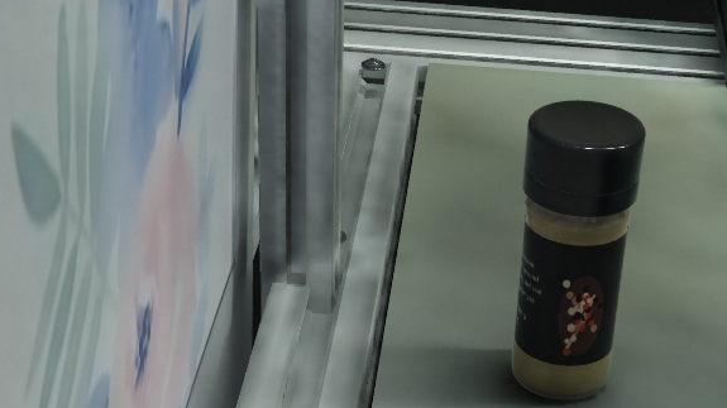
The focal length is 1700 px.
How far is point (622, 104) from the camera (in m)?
0.86
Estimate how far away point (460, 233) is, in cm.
73.9
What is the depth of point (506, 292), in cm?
69.9
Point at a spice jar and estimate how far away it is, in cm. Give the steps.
Location: (555, 326)
Edges: (518, 294), (618, 306)
Apparent size = sqrt((618 - 518)^2 + (306 - 294)^2) = 101 px
Physical size: about 3.7 cm
Distance from the camera = focal length * physical size / apparent size = 1700 * 3.7 / 101 = 62.3 cm
